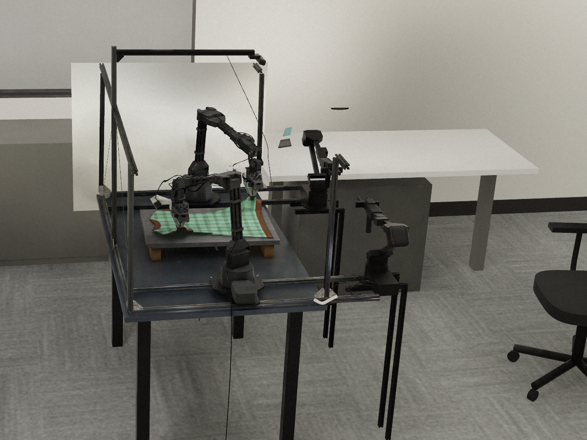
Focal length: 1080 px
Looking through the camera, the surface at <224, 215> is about 4.70 m away.
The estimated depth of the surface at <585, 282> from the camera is 5.13 m.
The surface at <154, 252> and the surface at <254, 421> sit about 0.90 m from each other.
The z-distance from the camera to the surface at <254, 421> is 4.71 m.
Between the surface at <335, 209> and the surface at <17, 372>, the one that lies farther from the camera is the surface at <17, 372>.
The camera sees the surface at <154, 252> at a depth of 4.43 m.
